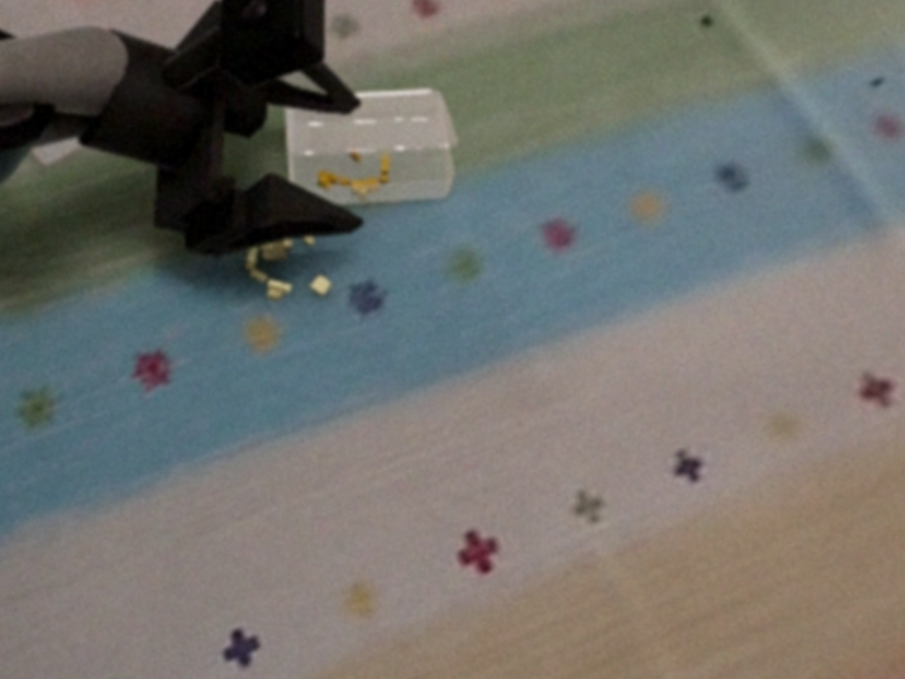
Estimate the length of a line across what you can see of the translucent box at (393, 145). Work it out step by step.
Real size ≈ 9.3 cm
Opposite edges: (288, 152), (457, 142)
Size in pixels = √((457 - 288)² + (152 - 142)²) = 169 px
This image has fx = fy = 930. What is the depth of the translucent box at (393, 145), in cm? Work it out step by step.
Distance from the camera = focal length × real size / size in pixels = 930 × 9.3 / 169 = 51.2 cm
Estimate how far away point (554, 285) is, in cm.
52.5
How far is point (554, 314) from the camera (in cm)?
51.5
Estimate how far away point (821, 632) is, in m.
0.435
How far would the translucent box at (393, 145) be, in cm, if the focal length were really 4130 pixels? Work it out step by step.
Distance from the camera = focal length × real size / size in pixels = 4130 × 9.3 / 169 = 227.3 cm
